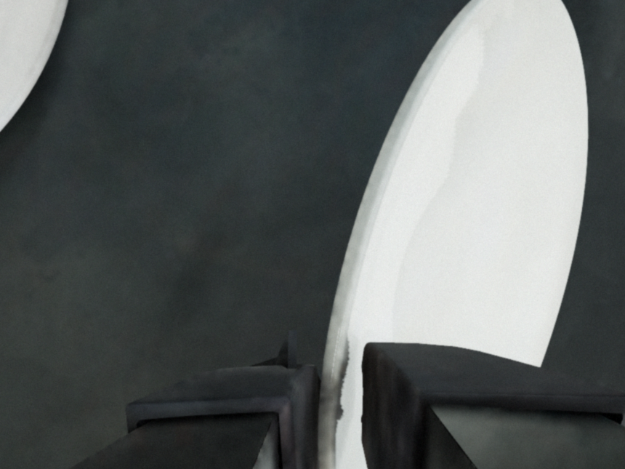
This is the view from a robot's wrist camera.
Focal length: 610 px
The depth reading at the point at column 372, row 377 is 7 cm.
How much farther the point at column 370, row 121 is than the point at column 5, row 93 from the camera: 9 cm.
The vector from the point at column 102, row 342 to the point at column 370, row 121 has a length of 10 cm.
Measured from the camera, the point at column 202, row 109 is 16 cm away.
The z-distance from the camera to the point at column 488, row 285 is 13 cm.
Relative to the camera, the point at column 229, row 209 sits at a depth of 17 cm.
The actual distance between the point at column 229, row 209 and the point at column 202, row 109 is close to 3 cm.
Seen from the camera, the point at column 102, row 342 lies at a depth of 16 cm.
